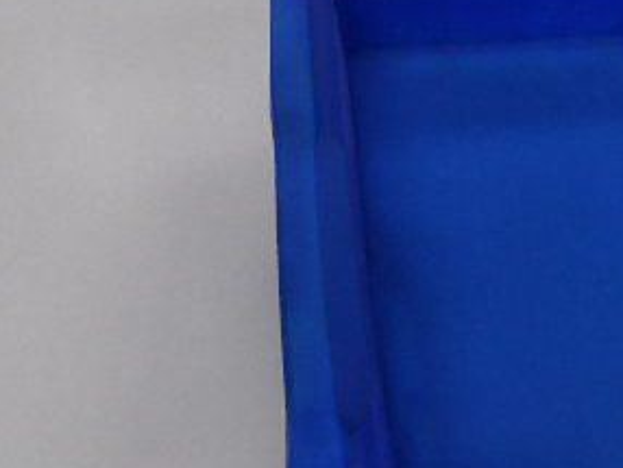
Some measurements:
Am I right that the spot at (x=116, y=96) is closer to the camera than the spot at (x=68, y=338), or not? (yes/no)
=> No.
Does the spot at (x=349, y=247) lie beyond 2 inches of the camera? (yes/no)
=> Yes.
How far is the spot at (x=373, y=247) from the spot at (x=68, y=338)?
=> About 4.9 inches.
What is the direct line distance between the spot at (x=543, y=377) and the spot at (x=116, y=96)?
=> About 9.2 inches.
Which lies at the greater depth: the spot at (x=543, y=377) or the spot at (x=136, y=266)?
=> The spot at (x=136, y=266).
